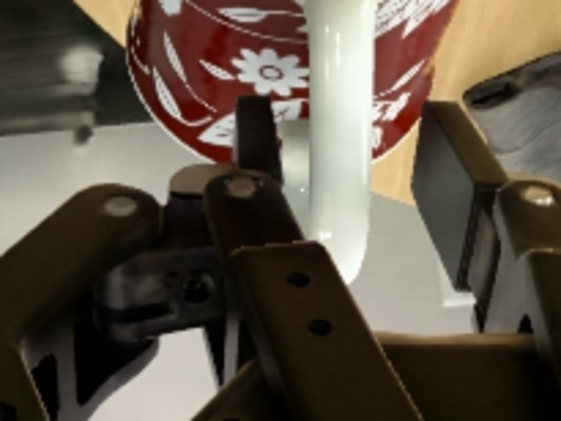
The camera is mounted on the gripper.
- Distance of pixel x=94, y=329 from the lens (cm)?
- Around 13.1cm
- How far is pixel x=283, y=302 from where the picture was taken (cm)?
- Around 9.6cm
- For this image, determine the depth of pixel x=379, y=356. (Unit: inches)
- Around 3.5in
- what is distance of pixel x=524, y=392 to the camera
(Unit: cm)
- Around 9.8cm
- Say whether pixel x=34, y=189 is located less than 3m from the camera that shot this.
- Yes
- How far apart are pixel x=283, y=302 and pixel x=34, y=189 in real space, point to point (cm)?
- Around 159.8cm
